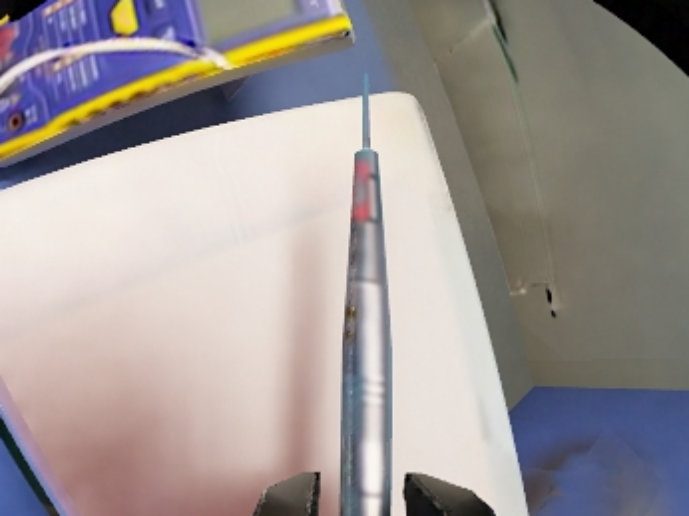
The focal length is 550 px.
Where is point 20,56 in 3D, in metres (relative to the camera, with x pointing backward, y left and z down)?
(-0.178, 0.122, -0.082)

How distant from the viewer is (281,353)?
0.422 feet

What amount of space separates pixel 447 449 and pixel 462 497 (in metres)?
0.090

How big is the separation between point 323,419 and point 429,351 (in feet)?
0.149

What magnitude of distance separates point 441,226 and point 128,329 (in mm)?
107

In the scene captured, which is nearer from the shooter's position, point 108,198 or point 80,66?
point 108,198

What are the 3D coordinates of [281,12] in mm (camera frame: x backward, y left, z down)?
(-170, 20, -82)

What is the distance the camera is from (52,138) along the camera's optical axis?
0.185m

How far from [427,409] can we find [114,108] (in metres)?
0.147

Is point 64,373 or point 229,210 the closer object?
point 64,373

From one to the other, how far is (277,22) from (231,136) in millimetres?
64

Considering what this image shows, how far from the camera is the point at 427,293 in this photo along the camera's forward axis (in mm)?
168

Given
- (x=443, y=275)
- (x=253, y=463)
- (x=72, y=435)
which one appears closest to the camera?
(x=72, y=435)

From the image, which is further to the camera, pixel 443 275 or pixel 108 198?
pixel 443 275

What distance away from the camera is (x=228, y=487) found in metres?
0.113

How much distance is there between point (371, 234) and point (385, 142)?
70 millimetres

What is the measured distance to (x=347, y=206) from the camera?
0.492 feet

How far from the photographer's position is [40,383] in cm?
9.0

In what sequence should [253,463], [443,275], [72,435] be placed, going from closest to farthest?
[72,435] < [253,463] < [443,275]

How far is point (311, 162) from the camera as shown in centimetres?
14.4

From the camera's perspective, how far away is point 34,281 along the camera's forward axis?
0.093 meters

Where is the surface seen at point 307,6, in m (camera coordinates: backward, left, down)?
(-0.169, 0.012, -0.083)

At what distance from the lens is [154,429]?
10.4 cm
